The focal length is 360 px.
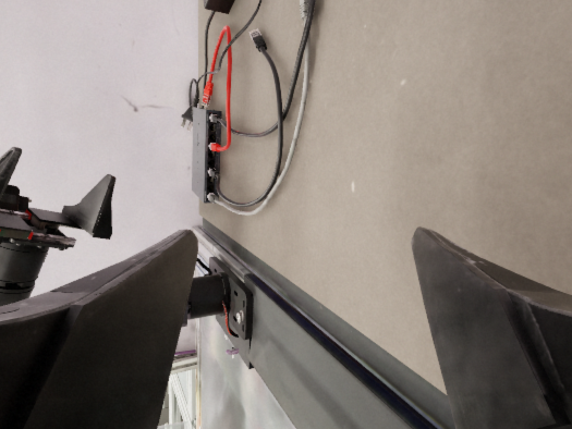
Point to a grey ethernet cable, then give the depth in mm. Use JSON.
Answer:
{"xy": [306, 89], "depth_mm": 351}

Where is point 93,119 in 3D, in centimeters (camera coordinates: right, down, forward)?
(-37.3, -18.8, 75.3)

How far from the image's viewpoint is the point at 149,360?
0.115m

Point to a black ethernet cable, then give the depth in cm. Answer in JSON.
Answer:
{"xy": [279, 147], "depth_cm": 39.6}

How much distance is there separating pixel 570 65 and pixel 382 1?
0.148 meters

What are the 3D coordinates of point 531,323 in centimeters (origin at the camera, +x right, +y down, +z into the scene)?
(5.3, 2.4, 7.5)

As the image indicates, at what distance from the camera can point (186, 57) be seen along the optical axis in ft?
2.633

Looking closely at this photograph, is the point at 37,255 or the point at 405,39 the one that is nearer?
the point at 405,39

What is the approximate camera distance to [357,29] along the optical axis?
11.01 inches

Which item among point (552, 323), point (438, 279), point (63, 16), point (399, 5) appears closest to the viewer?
point (552, 323)

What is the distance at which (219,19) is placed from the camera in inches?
23.97

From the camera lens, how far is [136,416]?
0.108m

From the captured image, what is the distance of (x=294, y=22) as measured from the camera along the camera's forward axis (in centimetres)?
37.4

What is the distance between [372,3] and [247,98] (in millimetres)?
270

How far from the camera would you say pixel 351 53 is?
0.289m

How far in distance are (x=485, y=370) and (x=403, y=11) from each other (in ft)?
0.753

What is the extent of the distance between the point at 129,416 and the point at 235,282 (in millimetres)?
446

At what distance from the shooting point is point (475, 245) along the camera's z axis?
19.4 centimetres

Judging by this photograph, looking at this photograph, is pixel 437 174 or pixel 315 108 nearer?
pixel 437 174
